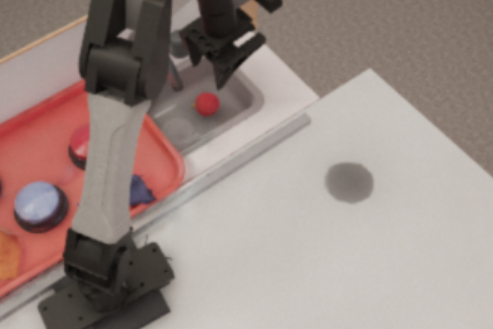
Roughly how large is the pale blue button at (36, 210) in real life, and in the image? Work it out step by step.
Real size ≈ 8.8 cm
Edge pixels: (20, 227), (59, 187)
Size in the image = √((59 - 20)² + (227 - 187)²) = 56 px
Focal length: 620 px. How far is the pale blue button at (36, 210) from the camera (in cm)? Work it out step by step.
Depth = focal length × real size / size in the image = 620 × 8.8 / 56 = 97.4 cm
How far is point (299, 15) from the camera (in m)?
2.26
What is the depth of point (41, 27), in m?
2.29
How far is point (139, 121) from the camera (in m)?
0.77
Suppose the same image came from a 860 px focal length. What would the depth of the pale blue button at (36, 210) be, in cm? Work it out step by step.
Depth = focal length × real size / size in the image = 860 × 8.8 / 56 = 135.1 cm
